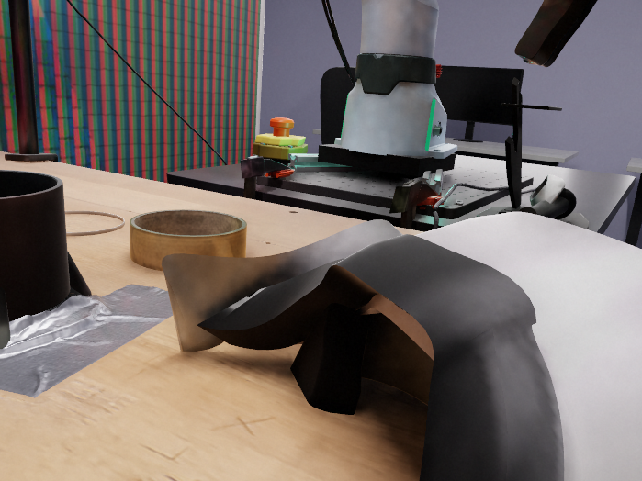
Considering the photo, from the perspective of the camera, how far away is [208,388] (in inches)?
9.21

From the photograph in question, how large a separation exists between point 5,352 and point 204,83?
1453mm

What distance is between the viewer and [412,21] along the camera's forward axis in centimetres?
78.5

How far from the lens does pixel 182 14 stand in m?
1.480

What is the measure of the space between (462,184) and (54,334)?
0.595 m

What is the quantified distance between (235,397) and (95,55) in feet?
4.092

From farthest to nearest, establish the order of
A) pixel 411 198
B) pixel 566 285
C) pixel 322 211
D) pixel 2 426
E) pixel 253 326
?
pixel 322 211 → pixel 411 198 → pixel 253 326 → pixel 2 426 → pixel 566 285

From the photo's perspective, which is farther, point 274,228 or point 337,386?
point 274,228

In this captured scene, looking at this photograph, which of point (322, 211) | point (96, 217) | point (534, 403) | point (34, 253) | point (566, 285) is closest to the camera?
point (534, 403)

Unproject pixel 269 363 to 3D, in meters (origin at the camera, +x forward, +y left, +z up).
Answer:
(0.260, 0.024, -0.057)

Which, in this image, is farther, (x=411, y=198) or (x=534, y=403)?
(x=411, y=198)

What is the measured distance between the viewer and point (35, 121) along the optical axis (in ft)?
2.546

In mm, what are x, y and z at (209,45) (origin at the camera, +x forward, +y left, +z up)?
(1592, 314, 550)

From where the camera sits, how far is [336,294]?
0.214m

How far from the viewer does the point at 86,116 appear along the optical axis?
128.5cm

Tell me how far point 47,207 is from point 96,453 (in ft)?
0.421

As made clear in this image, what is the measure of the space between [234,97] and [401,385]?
1602 millimetres

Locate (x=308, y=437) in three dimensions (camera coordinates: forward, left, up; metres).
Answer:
(0.206, 0.005, -0.073)

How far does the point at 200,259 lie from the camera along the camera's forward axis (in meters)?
0.250

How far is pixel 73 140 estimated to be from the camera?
1.266 metres

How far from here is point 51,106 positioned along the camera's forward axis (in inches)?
47.46

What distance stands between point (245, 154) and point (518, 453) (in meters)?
1.767

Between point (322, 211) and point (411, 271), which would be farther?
point (322, 211)
